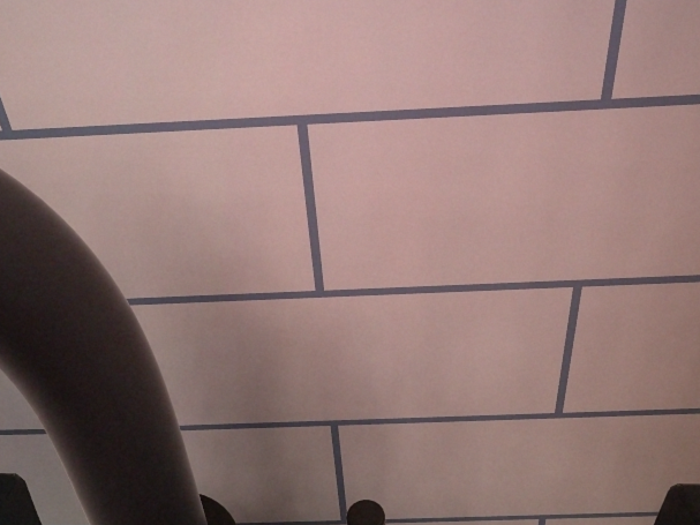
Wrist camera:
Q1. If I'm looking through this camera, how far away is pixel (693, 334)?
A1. 15.6 centimeters

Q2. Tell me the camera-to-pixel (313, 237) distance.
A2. 14.2 centimeters

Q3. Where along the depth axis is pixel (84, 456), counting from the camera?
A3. 12.3 centimeters

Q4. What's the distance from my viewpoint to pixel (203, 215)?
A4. 14.0 centimeters

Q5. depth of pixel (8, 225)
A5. 9.1 centimeters

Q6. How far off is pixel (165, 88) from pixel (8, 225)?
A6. 4.2 centimeters

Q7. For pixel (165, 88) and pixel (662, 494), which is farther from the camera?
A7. pixel (662, 494)

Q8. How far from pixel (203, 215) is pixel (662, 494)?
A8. 13.0 centimeters

